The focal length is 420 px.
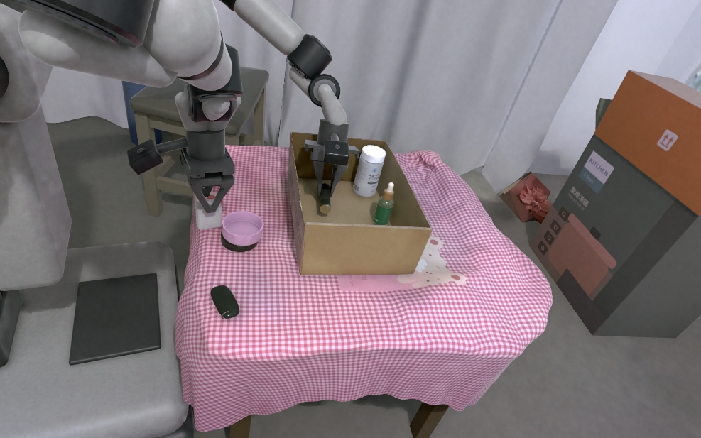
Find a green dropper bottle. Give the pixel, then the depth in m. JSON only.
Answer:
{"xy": [380, 216], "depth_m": 0.818}

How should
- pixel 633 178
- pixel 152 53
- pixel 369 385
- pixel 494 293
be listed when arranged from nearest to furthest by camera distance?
pixel 152 53 → pixel 369 385 → pixel 494 293 → pixel 633 178

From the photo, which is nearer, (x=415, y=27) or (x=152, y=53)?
(x=152, y=53)

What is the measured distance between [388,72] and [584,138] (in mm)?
1056

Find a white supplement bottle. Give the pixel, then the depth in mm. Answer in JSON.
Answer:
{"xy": [368, 186], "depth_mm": 885}

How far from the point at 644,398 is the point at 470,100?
1.193 meters

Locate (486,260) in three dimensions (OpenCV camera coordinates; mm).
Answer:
(256, 79, 795)

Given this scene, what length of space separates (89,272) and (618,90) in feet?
4.902

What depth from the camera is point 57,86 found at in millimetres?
1609

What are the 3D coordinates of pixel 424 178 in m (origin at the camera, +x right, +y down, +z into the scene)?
(0.178, -0.097, 1.019)

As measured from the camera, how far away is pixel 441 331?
0.647 meters

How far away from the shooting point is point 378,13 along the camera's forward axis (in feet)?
5.243

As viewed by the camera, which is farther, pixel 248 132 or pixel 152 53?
pixel 248 132

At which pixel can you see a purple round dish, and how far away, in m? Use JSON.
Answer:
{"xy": [236, 226], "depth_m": 0.729}

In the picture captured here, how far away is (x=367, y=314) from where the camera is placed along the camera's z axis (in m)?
0.650

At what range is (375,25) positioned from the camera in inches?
64.01

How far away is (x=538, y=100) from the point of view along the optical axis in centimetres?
176.4

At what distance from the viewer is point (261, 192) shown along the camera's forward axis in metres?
0.850

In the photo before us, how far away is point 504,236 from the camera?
34.02 inches

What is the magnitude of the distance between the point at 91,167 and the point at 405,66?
128.9cm
